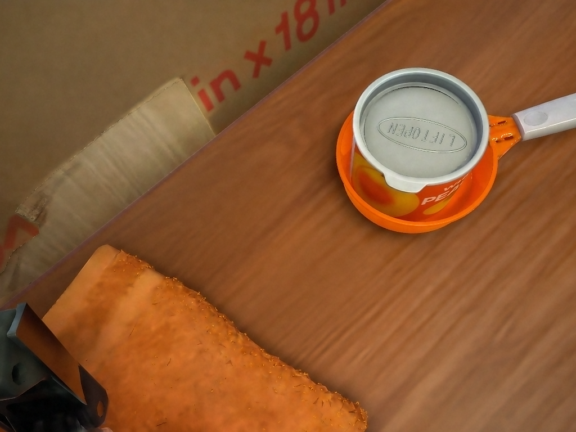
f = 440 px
How far is the metal container seen at 403,123 located from the surface at 453,161? Measure in centimeters.
Answer: 3.2 cm
Which sits closer to the camera, the surface at 453,161 or the surface at 521,221, in this frame?
Answer: the surface at 453,161
From this vantage point, how far off is the metal container seen at 403,123? Measure in centimeters.
Answer: 22.6 cm
How far is the surface at 535,277 from me, looking through this camera? Measure in centimeters.
Answer: 24.8 cm
Which lies at the greater depth: the surface at 76,13 or the surface at 211,61?
Answer: the surface at 211,61
